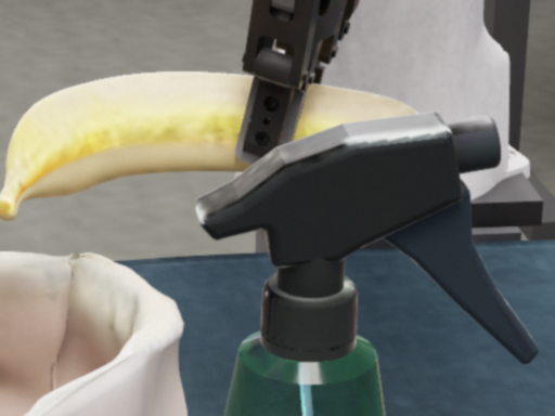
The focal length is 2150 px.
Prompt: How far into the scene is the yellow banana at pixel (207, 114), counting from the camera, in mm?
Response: 903 millimetres

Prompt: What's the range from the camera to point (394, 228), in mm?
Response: 592 millimetres

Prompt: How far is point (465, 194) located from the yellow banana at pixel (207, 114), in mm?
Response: 320 millimetres

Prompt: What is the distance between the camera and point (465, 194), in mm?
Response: 596 millimetres

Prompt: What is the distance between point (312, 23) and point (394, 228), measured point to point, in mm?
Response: 263 millimetres

